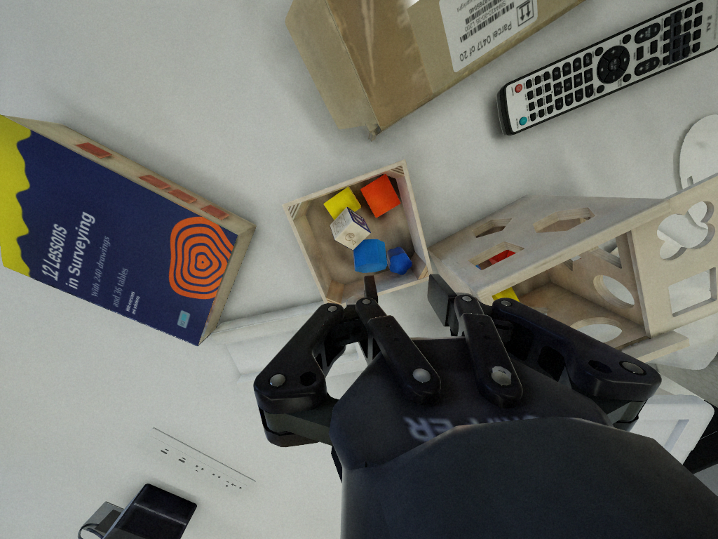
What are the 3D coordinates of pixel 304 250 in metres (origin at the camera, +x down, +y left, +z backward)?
(-0.020, 0.060, -0.248)

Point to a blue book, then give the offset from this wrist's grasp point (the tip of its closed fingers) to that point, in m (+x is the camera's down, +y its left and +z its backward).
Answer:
[87, 227], offset (-0.058, 0.337, -0.083)

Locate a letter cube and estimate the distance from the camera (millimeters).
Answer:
(346, 234), 244 millimeters

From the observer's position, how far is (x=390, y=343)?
8.6 centimetres

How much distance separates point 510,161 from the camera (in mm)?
274

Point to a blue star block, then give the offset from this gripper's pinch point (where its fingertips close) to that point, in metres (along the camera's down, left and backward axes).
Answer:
[395, 262], offset (-0.019, -0.013, -0.106)

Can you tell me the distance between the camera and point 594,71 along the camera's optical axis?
22.8 centimetres

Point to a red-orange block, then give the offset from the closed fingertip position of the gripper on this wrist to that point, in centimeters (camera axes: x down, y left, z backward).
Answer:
(377, 199), offset (-9.4, 0.9, -9.6)

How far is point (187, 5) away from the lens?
228mm

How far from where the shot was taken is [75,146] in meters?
0.238

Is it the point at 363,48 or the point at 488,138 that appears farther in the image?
the point at 488,138

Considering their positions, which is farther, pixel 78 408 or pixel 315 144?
pixel 78 408

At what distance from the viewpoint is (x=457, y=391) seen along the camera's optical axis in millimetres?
74

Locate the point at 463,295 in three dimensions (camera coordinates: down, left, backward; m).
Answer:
(0.015, -0.059, -0.129)

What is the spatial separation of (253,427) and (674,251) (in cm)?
69.3

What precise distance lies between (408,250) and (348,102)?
0.179 m

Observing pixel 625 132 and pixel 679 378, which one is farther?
pixel 679 378

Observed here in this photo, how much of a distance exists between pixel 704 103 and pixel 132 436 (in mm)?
978

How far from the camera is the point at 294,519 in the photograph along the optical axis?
1.711 feet

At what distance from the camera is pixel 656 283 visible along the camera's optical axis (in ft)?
0.614

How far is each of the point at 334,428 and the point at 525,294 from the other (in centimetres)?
35.6
